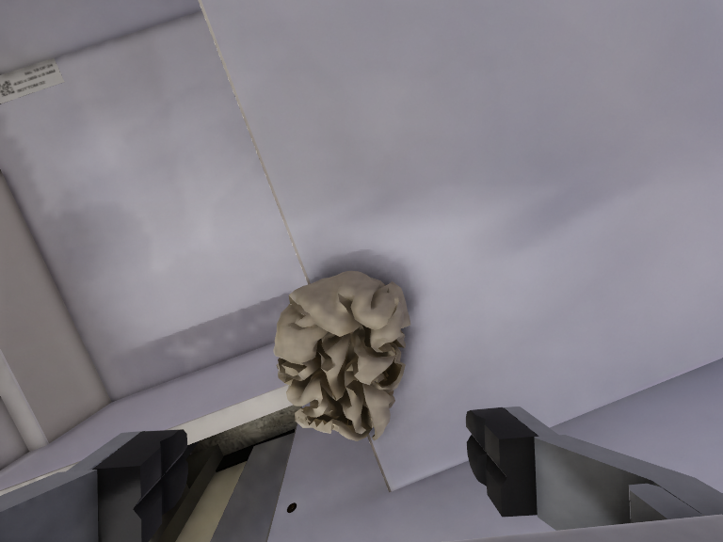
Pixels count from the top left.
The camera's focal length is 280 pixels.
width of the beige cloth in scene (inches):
2.7
